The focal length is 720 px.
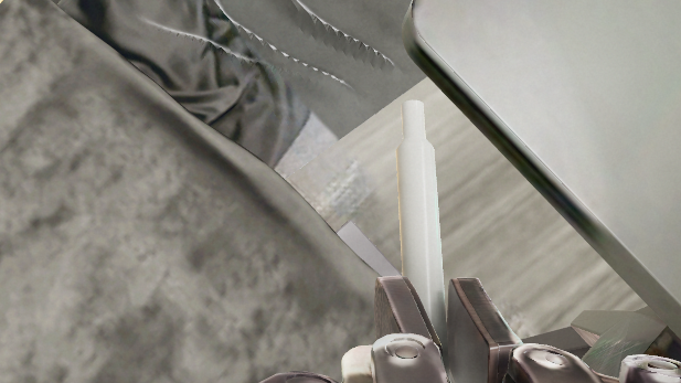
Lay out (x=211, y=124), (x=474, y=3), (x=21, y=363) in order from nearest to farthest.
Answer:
(x=21, y=363) < (x=474, y=3) < (x=211, y=124)

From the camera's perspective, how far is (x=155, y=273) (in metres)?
0.258

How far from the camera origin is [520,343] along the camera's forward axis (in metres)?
0.136

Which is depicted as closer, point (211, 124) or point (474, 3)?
point (474, 3)

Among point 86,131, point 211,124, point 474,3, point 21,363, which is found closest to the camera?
point 21,363

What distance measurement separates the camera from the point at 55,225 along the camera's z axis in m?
0.258

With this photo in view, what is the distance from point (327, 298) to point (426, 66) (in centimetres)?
11.3

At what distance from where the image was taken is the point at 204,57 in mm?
1241

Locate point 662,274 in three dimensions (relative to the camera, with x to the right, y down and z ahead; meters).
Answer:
(0.127, 0.033, 0.285)

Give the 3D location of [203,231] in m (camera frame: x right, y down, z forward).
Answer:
(-0.050, 0.015, 0.264)

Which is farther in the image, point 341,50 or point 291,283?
point 341,50

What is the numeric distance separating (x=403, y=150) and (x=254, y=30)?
3.753ft

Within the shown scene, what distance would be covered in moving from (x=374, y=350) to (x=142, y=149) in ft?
0.576

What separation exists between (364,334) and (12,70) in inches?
6.51

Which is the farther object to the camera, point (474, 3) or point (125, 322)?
point (474, 3)

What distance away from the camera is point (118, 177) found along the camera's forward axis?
0.872ft

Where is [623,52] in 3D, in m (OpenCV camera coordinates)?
(0.123, -0.060, 0.314)

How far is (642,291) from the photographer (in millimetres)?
296

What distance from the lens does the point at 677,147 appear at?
0.303 meters

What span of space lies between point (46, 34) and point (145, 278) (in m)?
0.104

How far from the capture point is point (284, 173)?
121.1 centimetres

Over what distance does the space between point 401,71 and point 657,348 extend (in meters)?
1.015

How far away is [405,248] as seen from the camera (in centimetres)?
17.7
